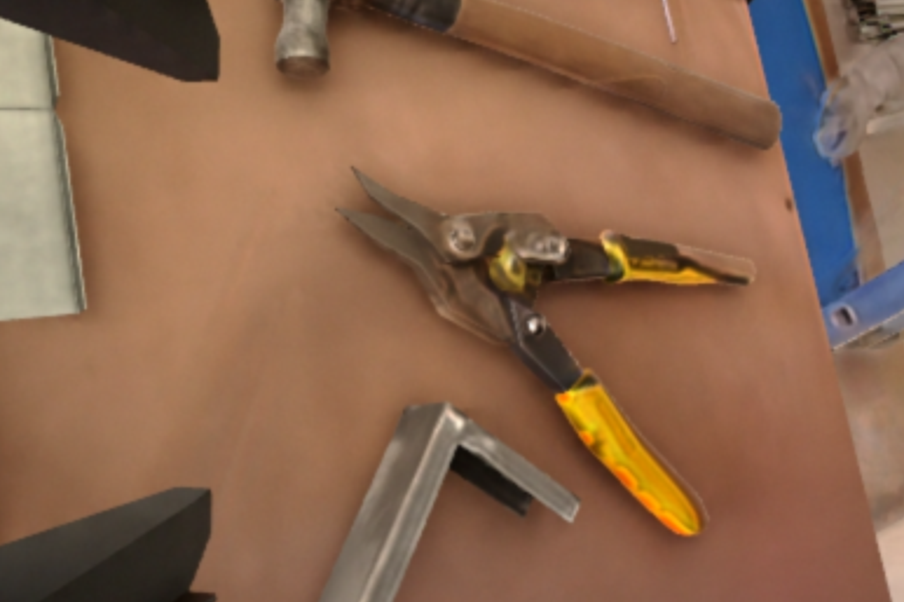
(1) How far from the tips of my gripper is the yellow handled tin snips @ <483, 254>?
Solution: ~187 millimeters
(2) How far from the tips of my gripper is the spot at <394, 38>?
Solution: ~225 millimeters
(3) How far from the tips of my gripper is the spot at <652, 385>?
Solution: ~289 millimeters
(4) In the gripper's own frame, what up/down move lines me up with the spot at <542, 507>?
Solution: down by 101 millimeters
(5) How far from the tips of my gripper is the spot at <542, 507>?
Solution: ~235 millimeters
